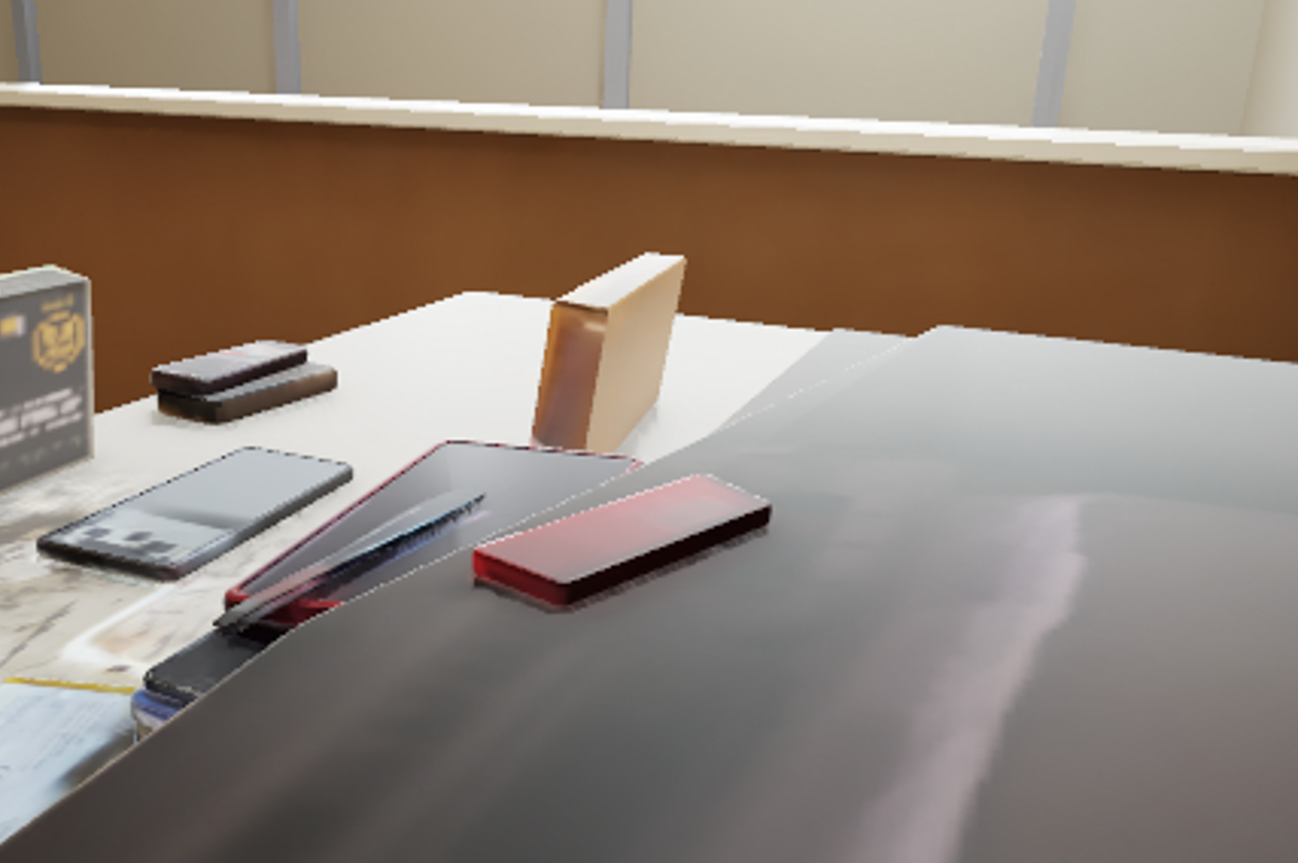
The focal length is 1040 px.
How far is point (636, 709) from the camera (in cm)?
15.2
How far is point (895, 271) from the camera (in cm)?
121.3
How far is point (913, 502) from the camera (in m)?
0.234
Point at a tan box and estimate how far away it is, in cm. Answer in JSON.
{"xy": [603, 405], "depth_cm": 54.9}
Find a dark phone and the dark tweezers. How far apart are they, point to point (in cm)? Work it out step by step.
Dark phone: at (247, 357), depth ≈ 68.9 cm
Dark tweezers: at (384, 542), depth ≈ 34.3 cm
Difference in the image plane ≈ 17.2 cm
Depth difference = 68.9 - 34.3 = 34.6 cm
Straight-line distance = √(difference in the image plane² + depth difference²) = √(17.2² + 34.6²) = 38.6 cm
